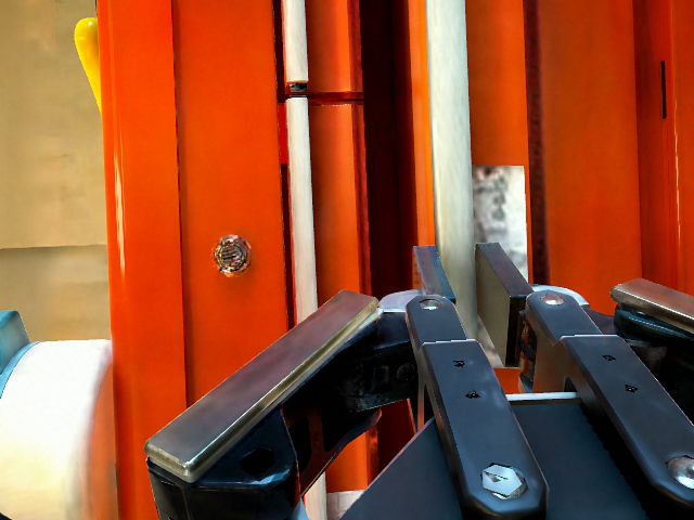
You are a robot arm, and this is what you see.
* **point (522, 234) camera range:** 188 millimeters
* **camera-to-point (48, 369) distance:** 264 millimeters
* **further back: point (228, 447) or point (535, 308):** Point (535, 308)
